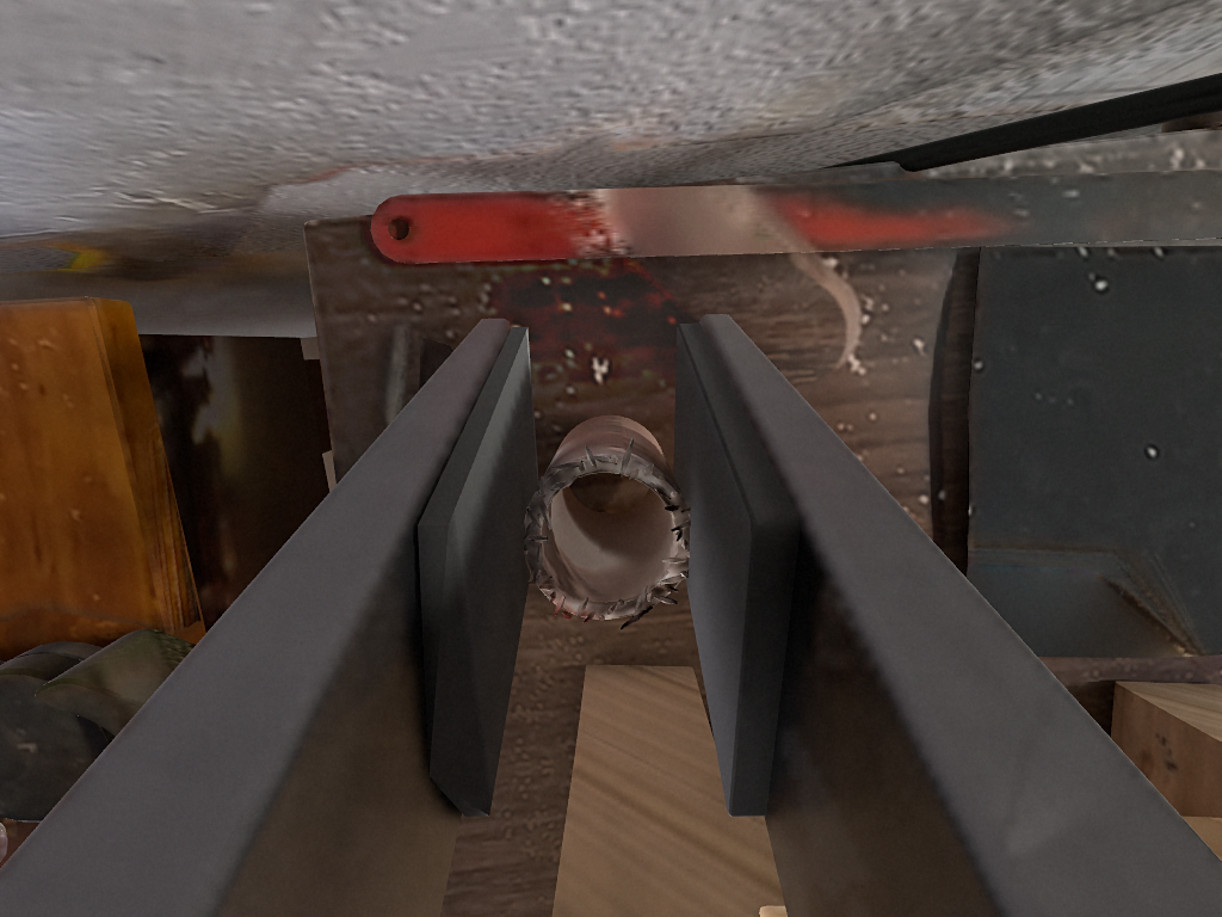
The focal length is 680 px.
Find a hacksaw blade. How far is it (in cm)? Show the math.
Position in the image: (1100, 203)
Opposite edges: (795, 183), (797, 253)
Size in pixels = sqrt((797 - 795)**2 + (253 - 183)**2) = 70 px
Actual size ~ 1.2 cm
Distance from the camera = focal length * actual size / size in pixels = 680 * 1.2 / 70 = 11.7 cm
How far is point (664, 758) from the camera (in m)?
0.10
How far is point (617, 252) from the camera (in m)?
0.12
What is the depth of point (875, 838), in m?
0.03
